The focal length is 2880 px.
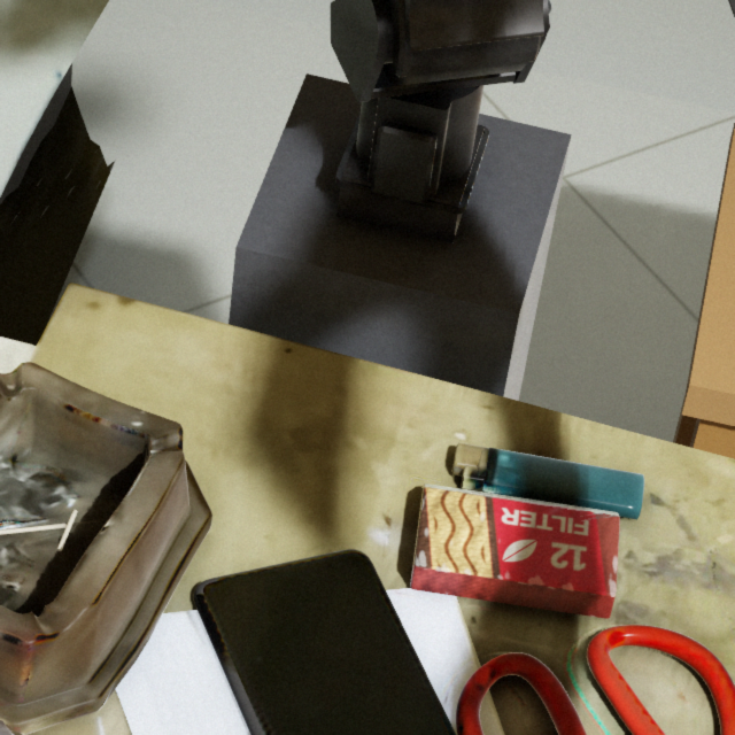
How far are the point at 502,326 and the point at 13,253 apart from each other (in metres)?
0.809

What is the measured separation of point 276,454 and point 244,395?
0.126 feet

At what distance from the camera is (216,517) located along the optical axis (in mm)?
1257

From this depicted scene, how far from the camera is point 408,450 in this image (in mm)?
1297

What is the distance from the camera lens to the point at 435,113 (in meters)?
1.350

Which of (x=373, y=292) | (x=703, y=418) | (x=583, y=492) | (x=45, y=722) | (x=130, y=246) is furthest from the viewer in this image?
(x=130, y=246)

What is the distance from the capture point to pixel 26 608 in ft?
3.899

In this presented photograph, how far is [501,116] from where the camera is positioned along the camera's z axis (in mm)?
2430

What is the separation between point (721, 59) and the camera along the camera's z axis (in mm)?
2521

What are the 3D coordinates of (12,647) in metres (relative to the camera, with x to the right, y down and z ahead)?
(-0.140, 0.110, 1.135)

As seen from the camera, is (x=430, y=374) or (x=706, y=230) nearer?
(x=430, y=374)

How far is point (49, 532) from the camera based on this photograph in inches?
48.03

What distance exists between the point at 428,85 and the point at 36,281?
33.63 inches

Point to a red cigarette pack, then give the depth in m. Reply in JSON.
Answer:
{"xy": [556, 547], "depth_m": 1.240}

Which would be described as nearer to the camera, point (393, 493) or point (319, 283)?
point (393, 493)

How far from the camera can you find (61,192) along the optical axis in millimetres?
2208

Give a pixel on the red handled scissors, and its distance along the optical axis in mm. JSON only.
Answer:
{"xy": [671, 641], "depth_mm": 1220}

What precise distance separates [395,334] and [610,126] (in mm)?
1070

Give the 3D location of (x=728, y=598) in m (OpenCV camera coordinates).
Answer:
(0.157, 0.101, 1.254)
